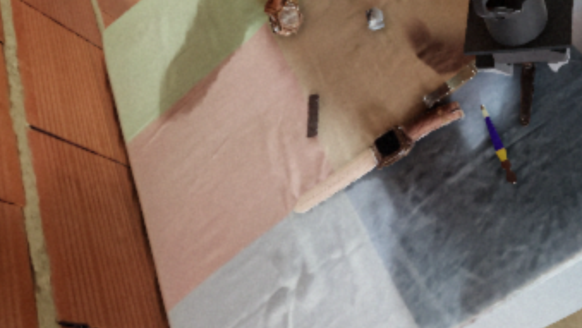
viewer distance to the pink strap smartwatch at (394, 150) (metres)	0.656
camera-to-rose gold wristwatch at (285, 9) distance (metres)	0.822
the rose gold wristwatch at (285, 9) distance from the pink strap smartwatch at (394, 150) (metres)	0.304
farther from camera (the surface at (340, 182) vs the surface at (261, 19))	surface at (261, 19)
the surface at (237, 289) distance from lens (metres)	0.727
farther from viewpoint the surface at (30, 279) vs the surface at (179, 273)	surface at (179, 273)
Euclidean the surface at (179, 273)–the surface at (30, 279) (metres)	0.190
